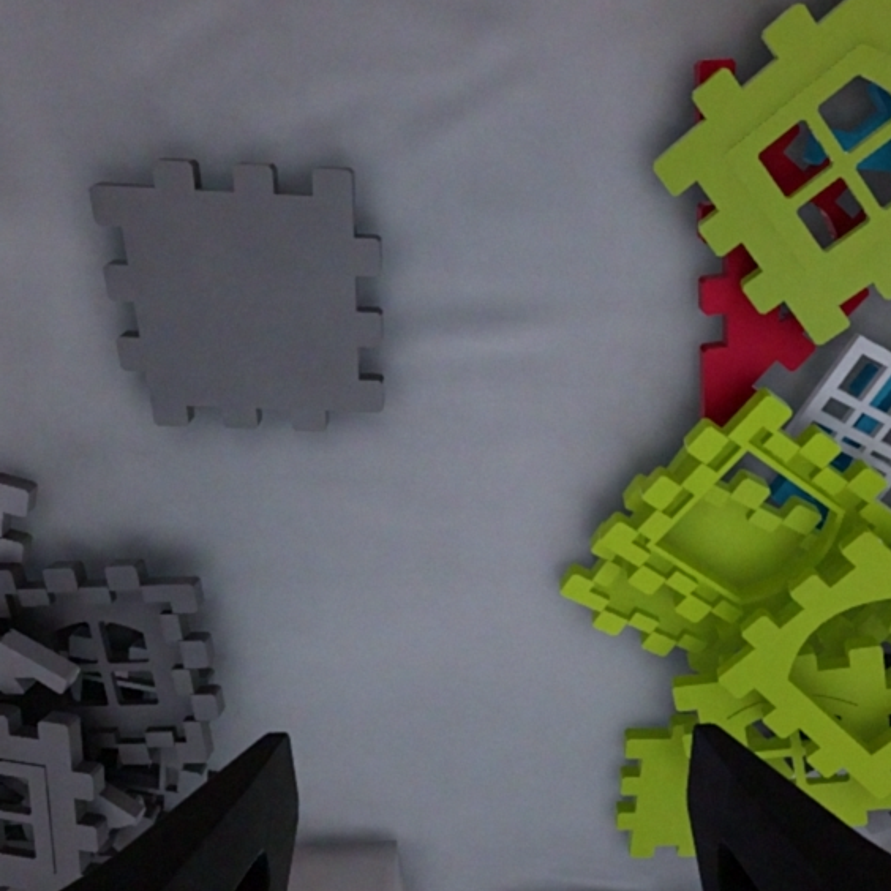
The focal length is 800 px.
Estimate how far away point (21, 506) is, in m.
0.177
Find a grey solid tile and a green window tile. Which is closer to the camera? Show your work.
Grey solid tile: at (275, 275), depth: about 15.5 cm
Green window tile: at (868, 40), depth: about 13.2 cm
Comparison: 13.2 < 15.5
Answer: green window tile
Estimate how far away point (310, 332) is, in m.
0.160
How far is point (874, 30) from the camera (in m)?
0.131
